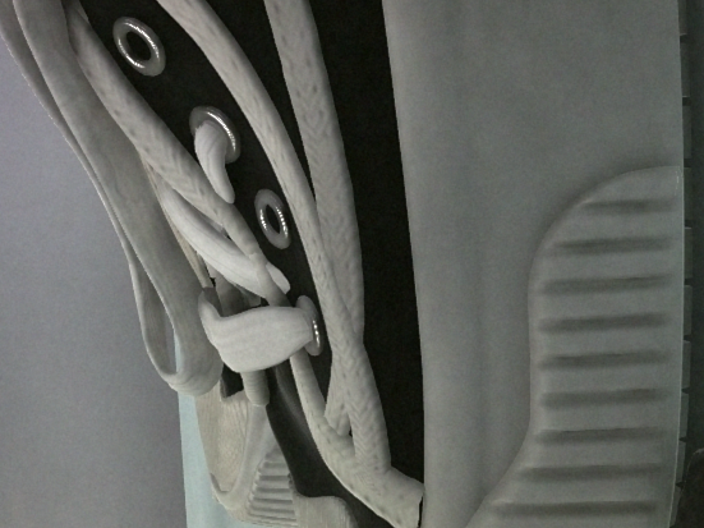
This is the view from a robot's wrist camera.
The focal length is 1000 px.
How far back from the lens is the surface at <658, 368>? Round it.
The camera is 12 centimeters from the surface at <658, 368>.
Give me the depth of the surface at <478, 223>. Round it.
Looks like 12 centimeters.
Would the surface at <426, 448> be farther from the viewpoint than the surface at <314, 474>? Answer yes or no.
No
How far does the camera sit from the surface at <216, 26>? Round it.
Roughly 13 centimeters.
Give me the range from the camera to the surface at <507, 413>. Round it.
I'd estimate 13 centimeters.
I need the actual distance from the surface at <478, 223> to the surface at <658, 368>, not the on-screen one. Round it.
Roughly 3 centimeters in a straight line.
